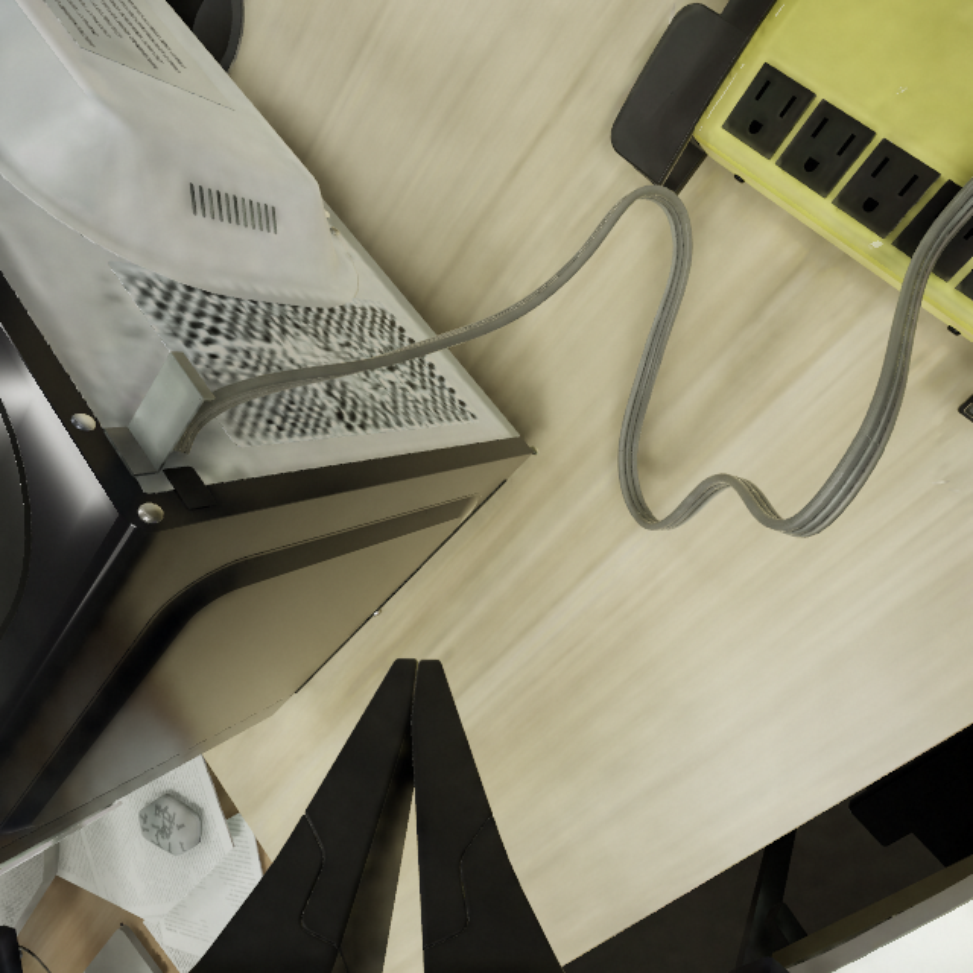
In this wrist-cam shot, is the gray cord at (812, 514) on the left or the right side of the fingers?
right
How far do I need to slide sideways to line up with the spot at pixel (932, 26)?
From here, 176 mm right.
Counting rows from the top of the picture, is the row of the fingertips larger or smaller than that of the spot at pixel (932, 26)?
The row number is larger for the fingertips.
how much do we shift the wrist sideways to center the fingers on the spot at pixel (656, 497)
Close to 103 mm right.
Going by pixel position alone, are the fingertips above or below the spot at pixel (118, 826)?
In the image, the fingertips are above the spot at pixel (118, 826).
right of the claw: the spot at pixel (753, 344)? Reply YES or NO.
YES
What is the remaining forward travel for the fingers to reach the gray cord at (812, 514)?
Looks like 73 mm.
